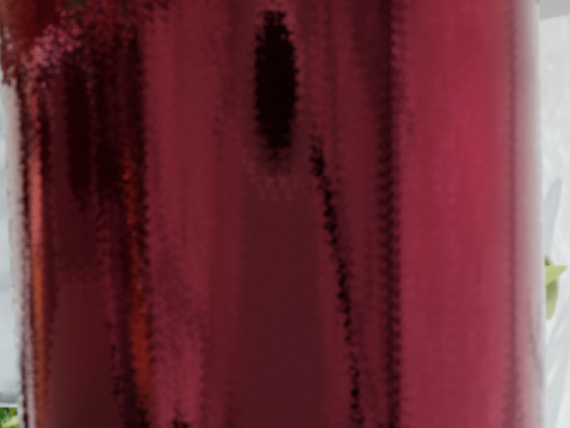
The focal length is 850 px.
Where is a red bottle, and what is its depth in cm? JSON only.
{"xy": [194, 120], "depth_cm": 6.1}
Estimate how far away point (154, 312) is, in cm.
6.2
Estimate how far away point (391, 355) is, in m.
0.062
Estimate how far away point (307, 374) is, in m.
0.061
